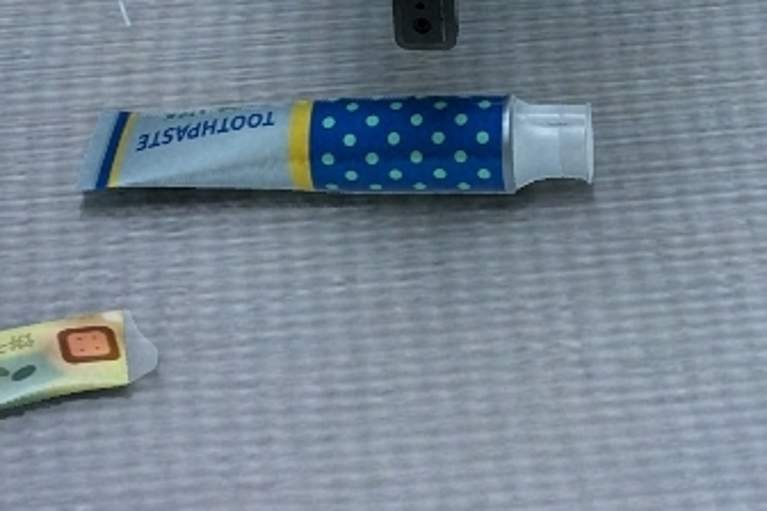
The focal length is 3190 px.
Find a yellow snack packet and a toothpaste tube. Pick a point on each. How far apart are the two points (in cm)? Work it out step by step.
Yellow snack packet: at (7, 377), depth ≈ 110.5 cm
Toothpaste tube: at (498, 156), depth ≈ 117.5 cm
Offset in the image plane ≈ 18.5 cm
Depth offset = 117.5 - 110.5 = 7.0 cm
Straight-line distance = √(offset in the image plane² + depth offset²) = √(18.5² + 7.0²) = 19.8 cm
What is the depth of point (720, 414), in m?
1.101
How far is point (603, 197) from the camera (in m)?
1.203
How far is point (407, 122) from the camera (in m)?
1.179
